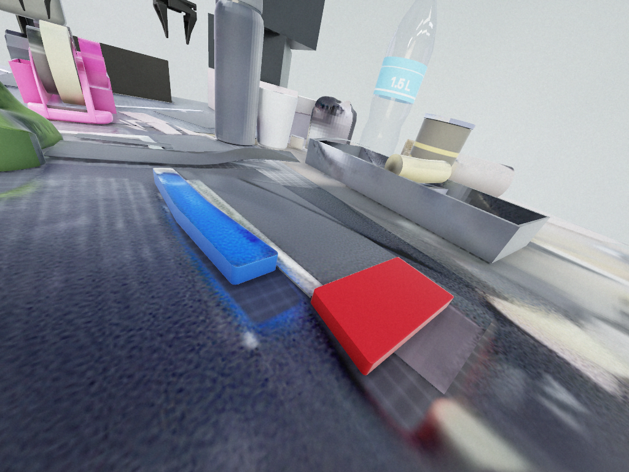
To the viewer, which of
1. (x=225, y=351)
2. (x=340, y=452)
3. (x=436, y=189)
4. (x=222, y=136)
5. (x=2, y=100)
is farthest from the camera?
(x=222, y=136)

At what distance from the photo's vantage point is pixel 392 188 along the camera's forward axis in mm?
304

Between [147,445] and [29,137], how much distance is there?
0.883 ft

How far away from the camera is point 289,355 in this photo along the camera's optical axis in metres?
0.11

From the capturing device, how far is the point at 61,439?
0.07 m

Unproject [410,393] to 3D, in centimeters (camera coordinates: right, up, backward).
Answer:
(4.4, -7.3, -10.4)

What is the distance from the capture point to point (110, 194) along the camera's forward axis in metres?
0.19

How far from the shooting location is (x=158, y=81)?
64.1 centimetres

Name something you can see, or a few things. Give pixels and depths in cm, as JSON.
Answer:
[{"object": "grey tray", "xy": [478, 211], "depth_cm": 23.7}, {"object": "water bottle", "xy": [422, 26], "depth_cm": 37.9}, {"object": "red rectangular block", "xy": [392, 313], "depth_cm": 12.9}, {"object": "dark grey tumbler", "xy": [234, 70], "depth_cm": 36.2}, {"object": "pink tape dispenser", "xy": [34, 62], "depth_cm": 28.7}, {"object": "pink paper strips", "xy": [153, 120], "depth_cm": 43.7}]

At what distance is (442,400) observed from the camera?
105 millimetres

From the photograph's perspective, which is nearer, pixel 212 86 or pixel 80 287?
pixel 80 287

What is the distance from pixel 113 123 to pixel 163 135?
8.6 cm

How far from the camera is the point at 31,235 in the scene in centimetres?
13.4

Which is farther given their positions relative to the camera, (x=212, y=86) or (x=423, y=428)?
(x=212, y=86)

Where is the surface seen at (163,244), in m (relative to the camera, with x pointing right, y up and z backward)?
(-0.102, -0.006, -0.152)

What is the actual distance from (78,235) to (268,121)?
0.37 metres

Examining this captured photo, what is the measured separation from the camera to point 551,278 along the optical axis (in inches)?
9.60

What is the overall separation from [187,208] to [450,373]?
194 mm
